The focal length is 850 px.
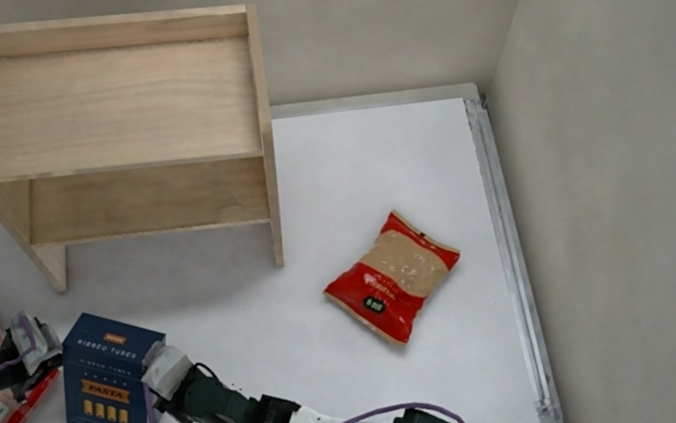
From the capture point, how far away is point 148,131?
1155mm

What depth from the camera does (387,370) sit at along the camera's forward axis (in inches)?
57.13

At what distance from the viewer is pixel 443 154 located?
5.378ft

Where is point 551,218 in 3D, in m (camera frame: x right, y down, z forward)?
(0.363, 0.013, 1.431)

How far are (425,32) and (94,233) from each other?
67.7cm

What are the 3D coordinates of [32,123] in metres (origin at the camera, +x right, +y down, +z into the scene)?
(-0.408, -0.117, 1.155)

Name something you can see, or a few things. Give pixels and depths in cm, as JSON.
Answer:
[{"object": "red pasta bag", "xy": [415, 268], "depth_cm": 147.0}, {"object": "light wooden shelf", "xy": [117, 157], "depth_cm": 113.6}]

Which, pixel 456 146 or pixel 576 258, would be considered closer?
pixel 576 258

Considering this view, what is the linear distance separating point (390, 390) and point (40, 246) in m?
0.615

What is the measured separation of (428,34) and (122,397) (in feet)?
2.685

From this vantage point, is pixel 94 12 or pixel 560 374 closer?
pixel 94 12

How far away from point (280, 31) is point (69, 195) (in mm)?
447

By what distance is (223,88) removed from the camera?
118.8 cm

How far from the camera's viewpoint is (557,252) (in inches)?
55.90

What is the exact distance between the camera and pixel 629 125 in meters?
1.093

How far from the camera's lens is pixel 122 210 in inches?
52.95

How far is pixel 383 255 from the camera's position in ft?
4.841

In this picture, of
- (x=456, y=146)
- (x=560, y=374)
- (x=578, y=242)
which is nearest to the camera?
(x=578, y=242)
